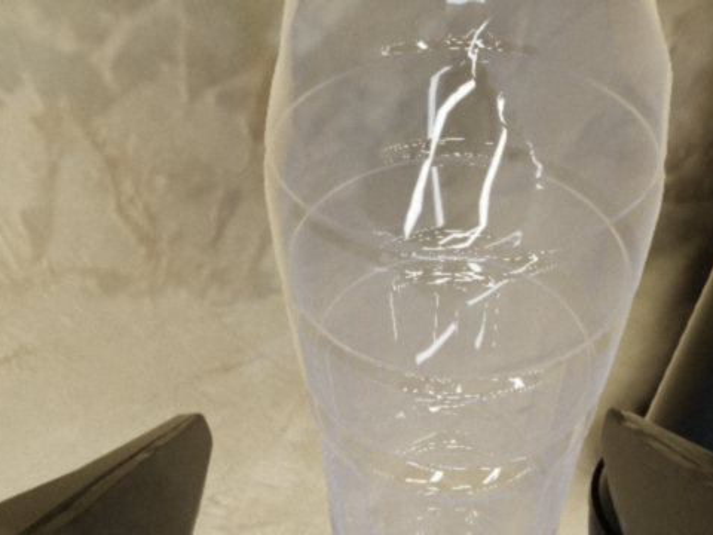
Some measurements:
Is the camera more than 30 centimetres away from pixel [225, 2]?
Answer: no
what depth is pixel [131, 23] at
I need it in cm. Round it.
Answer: That's 13 centimetres.
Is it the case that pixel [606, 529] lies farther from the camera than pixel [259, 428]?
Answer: no
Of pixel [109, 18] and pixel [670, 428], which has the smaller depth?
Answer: Pixel [109, 18] is closest.
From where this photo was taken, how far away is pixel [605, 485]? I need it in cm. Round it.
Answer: It's roughly 19 centimetres from the lens.
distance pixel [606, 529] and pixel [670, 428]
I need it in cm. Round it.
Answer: 5 centimetres
